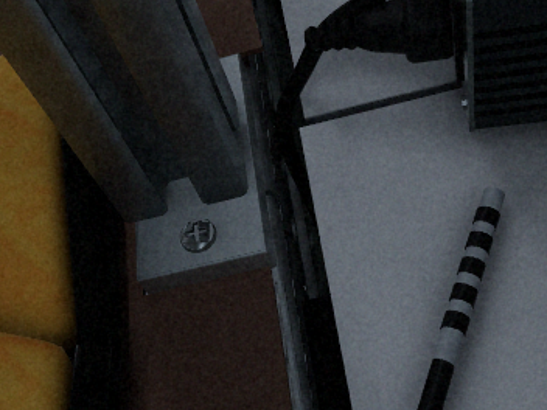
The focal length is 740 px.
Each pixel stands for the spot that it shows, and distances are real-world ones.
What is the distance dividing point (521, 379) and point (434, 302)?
29mm

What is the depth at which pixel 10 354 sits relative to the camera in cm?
17.7

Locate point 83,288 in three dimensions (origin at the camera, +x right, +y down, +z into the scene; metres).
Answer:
(-0.053, 0.023, 0.203)

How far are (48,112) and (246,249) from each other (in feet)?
0.22

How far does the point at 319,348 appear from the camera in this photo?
0.23m

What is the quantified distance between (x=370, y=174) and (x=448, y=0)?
0.06 meters

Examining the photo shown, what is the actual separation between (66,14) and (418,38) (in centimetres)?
10.5

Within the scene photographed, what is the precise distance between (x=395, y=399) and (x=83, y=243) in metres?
0.10

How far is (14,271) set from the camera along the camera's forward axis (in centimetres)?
20.6

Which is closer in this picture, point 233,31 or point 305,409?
point 305,409

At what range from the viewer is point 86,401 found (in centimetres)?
17.4

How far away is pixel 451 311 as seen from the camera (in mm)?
202

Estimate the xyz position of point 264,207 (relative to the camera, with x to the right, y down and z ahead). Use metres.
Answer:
(-0.003, 0.001, 0.221)

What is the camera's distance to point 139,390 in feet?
0.67

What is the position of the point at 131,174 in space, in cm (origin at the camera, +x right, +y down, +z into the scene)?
(-4.0, -0.8, 20.5)

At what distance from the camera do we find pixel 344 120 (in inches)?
9.89

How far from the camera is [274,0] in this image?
1.340 ft

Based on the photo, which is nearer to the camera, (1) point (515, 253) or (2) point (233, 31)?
(1) point (515, 253)

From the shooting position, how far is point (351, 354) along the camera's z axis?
208mm

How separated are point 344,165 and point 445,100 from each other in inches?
1.56
